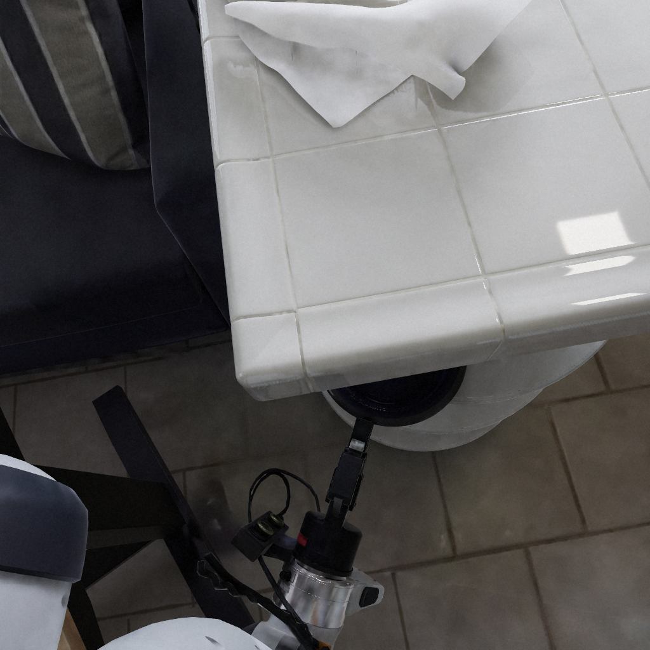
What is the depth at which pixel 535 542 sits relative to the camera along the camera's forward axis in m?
1.176

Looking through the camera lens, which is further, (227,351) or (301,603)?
(227,351)

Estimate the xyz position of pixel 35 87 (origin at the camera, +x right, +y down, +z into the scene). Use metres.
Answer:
(-0.522, -0.428, 0.922)

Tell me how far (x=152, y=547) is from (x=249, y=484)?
27.1 centimetres

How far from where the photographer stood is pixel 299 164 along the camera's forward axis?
45.9 cm

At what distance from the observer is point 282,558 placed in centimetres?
59.1

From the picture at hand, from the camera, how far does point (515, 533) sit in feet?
3.890

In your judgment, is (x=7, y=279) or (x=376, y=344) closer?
(x=376, y=344)

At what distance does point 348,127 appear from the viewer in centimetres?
46.9

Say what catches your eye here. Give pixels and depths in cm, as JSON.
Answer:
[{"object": "white crumpled paper towel", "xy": [445, 35], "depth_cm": 43.2}]

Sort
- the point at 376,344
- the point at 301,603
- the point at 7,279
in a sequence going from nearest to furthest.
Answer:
the point at 376,344
the point at 301,603
the point at 7,279

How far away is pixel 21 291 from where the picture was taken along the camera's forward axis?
1009 mm

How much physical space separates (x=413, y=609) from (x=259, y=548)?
751mm

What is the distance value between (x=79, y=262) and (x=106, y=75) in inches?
13.96

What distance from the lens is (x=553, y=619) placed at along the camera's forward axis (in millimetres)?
1120

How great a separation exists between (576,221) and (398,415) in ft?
1.037

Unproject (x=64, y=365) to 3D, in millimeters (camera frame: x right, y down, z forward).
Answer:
(-718, 111, 1408)

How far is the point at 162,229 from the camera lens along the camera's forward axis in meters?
1.042
